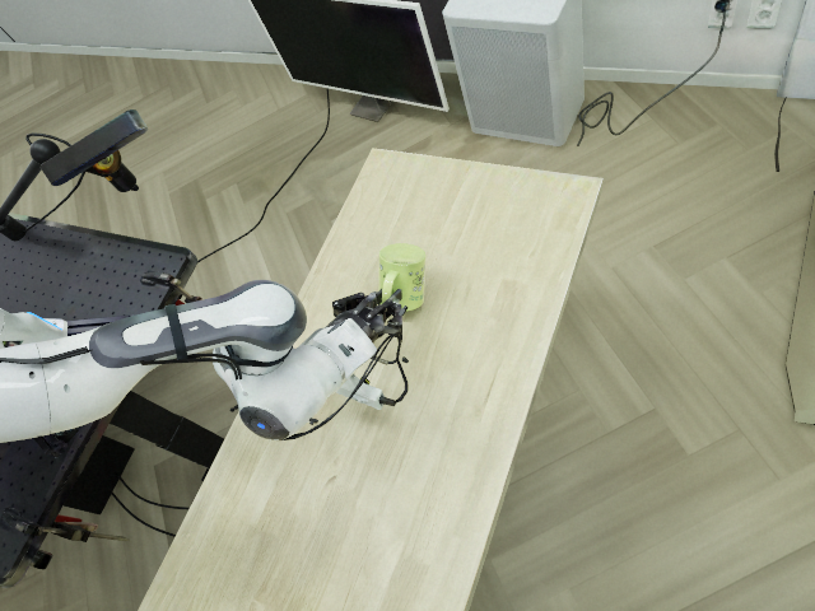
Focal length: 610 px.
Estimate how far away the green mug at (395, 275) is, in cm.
107.7
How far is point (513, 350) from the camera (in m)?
1.052
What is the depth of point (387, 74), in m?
2.119
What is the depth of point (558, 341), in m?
1.776
